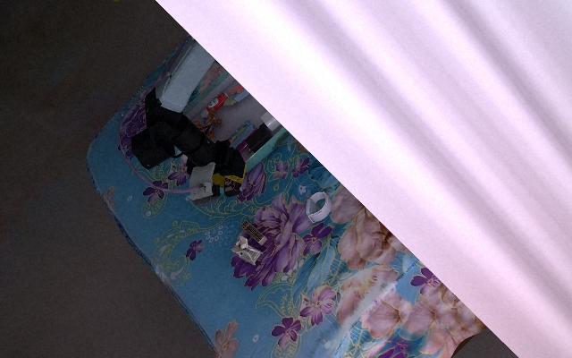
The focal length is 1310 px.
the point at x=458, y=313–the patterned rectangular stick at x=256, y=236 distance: 0.45 metres
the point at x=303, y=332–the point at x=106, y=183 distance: 0.83 metres
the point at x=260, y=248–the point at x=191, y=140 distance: 0.27 metres
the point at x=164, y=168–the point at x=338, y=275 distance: 0.68 metres
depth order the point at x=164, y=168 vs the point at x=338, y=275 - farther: The point at x=164, y=168
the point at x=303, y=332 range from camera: 2.43 metres
